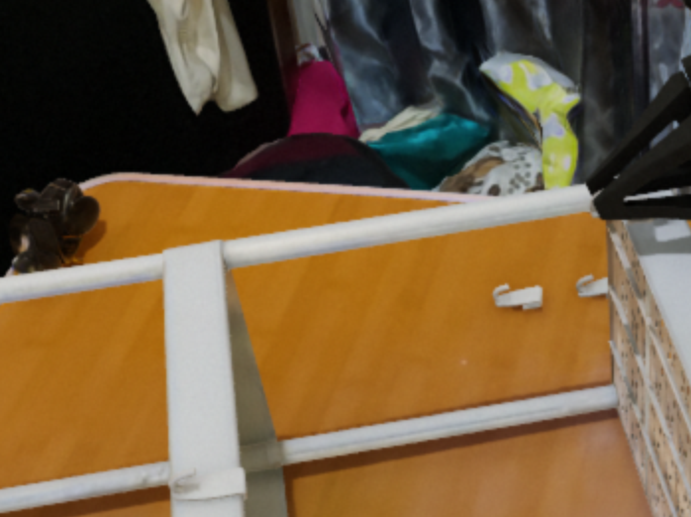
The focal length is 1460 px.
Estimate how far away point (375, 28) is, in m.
2.230
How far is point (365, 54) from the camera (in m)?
2.268
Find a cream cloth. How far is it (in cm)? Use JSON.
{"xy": [200, 62], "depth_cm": 205.9}
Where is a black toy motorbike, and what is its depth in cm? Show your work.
Position in the image: (32, 240)
Endpoints: (8, 229), (96, 221)
Size in pixels = sqrt((96 - 8)**2 + (229 - 221)**2) = 88 px
Real size ~ 6.9 cm
Depth = focal length * real size / size in pixels = 1460 * 6.9 / 88 = 114.5 cm
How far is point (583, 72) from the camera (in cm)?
201.5
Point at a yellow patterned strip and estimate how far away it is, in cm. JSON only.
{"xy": [531, 84], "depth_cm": 210.0}
